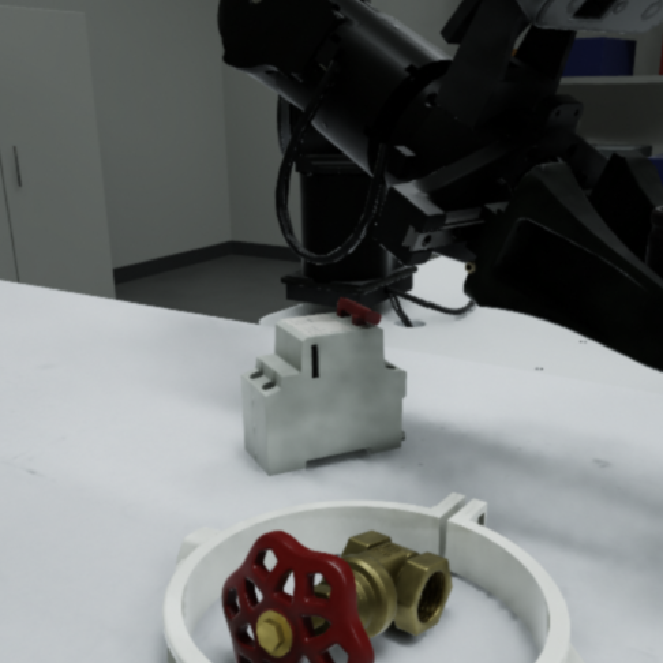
Can I get the width of the circuit breaker at (330, 355) in centimeters? Tell me briefly.
For the circuit breaker at (330, 355), the width is 7.7 cm.

